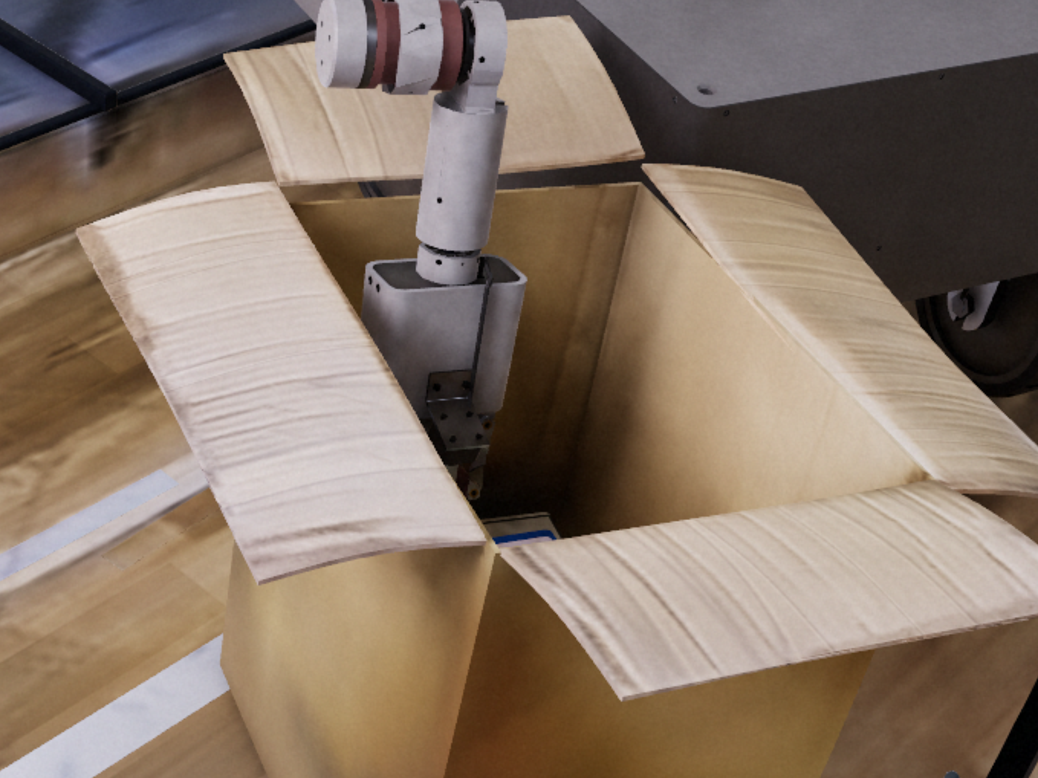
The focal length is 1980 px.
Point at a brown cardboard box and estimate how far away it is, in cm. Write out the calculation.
Pixel: (716, 442)
Edge pixels: (228, 590), (943, 352)
Apparent size = sqrt((943 - 228)**2 + (590 - 352)**2) = 754 px
Physical size ~ 46.3 cm
Depth = focal length * physical size / apparent size = 1980 * 46.3 / 754 = 121.6 cm
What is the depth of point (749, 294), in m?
1.106
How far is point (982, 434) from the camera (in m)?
1.050
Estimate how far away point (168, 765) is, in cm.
131.7
